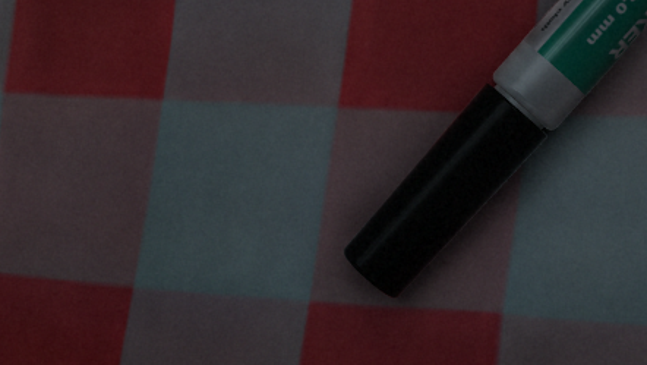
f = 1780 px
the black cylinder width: 1.5 cm
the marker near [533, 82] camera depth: 33.7 cm
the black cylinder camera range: 34.1 cm
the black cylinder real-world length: 4.4 cm
